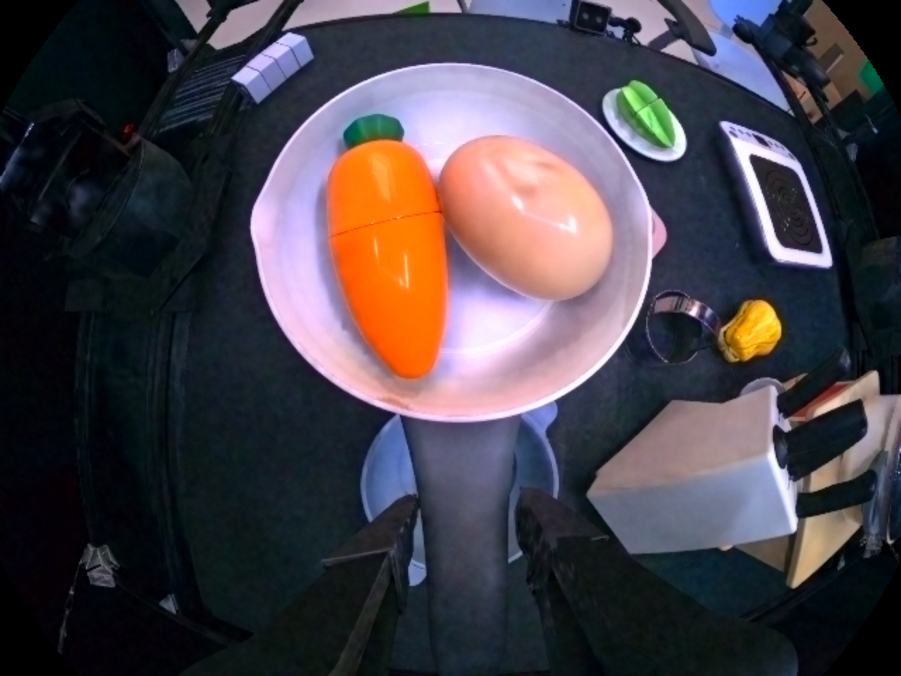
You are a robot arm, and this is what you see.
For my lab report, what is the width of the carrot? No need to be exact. Somewhere near 3 centimeters.
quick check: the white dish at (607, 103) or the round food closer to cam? I'd say the round food.
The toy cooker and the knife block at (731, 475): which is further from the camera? The more distant is the toy cooker.
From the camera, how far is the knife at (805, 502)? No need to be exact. The depth is 10 centimeters.
